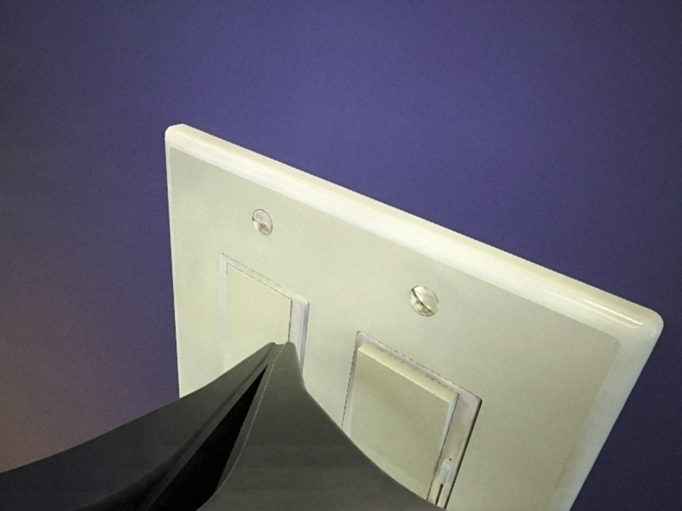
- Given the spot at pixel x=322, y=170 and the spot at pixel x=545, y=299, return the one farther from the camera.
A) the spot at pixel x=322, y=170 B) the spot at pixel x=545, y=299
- A)
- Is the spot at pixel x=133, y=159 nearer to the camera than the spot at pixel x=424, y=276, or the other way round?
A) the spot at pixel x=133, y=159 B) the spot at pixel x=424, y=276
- B)
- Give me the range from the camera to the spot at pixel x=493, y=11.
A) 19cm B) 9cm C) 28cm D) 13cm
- B)
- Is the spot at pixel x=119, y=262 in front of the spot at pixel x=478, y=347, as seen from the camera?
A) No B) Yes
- A)
